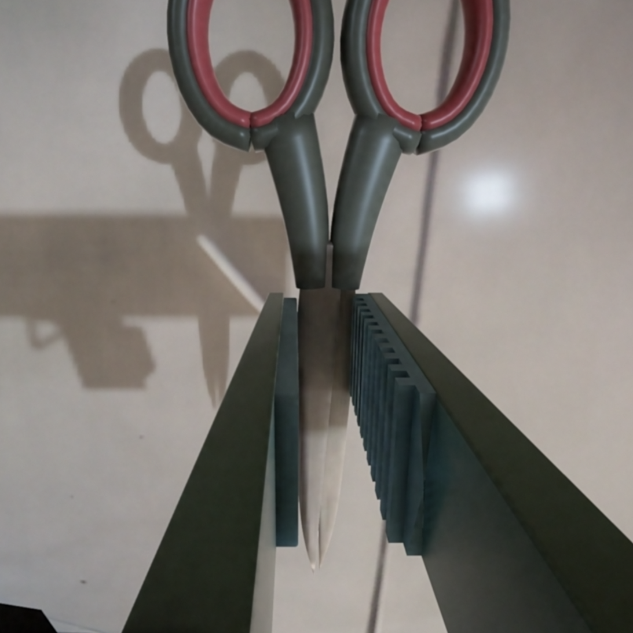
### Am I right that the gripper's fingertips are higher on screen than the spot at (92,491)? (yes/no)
yes

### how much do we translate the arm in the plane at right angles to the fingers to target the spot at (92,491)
left: 109 millimeters, down: 114 millimeters

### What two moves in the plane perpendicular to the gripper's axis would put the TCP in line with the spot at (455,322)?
right: 65 millimeters, down: 24 millimeters

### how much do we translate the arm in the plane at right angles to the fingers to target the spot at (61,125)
left: 101 millimeters, up: 59 millimeters

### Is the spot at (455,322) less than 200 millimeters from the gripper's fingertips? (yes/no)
yes

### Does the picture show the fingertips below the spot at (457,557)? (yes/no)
no

